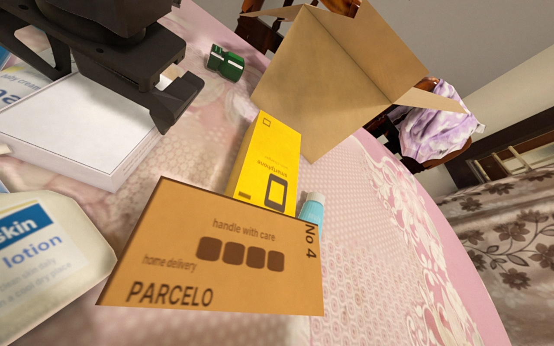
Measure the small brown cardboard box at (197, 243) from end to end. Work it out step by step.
Real size ≈ 15.6 cm
Edges: (127, 240), (319, 249)
Size in pixels = sqrt((319 - 127)^2 + (249 - 240)^2) = 192 px
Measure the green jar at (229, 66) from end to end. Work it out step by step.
Real size ≈ 5.0 cm
Edges: (224, 77), (236, 54)
Size in pixels = sqrt((236 - 224)^2 + (77 - 54)^2) = 26 px
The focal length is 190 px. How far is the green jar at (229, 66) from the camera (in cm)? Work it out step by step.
Distance from the camera = focal length * real size / size in pixels = 190 * 5.0 / 26 = 36.5 cm
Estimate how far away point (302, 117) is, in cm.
36.4
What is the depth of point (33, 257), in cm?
12.2
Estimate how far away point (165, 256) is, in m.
0.119
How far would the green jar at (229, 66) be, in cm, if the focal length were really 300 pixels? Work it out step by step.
Distance from the camera = focal length * real size / size in pixels = 300 * 5.0 / 26 = 57.7 cm
